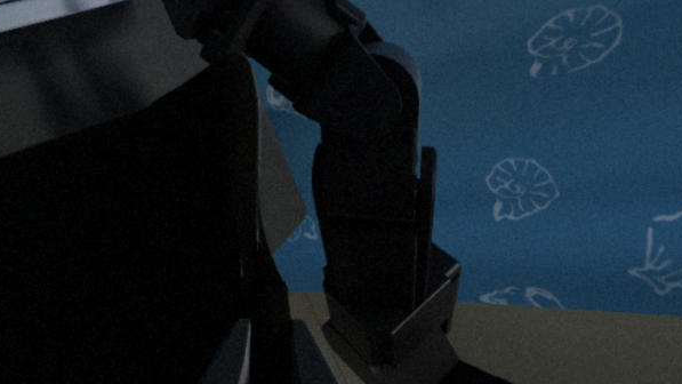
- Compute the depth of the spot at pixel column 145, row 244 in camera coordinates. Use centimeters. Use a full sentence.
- In this image, the depth of the spot at pixel column 145, row 244 is roughly 14.4 centimeters.
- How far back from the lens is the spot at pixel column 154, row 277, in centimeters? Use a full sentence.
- The spot at pixel column 154, row 277 is at a depth of 13.7 centimeters.
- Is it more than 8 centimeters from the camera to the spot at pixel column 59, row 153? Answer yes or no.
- yes
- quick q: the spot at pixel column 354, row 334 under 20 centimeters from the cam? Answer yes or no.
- no
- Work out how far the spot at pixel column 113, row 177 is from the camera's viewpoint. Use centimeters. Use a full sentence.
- The camera sees the spot at pixel column 113, row 177 at a depth of 16.8 centimeters.
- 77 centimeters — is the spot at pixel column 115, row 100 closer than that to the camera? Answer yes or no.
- yes
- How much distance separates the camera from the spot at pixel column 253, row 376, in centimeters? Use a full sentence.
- The spot at pixel column 253, row 376 lies at roughly 9.6 centimeters from the camera.
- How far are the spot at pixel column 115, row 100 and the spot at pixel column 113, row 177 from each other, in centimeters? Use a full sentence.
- A straight line from the spot at pixel column 115, row 100 to the spot at pixel column 113, row 177 would be 33.2 centimeters long.
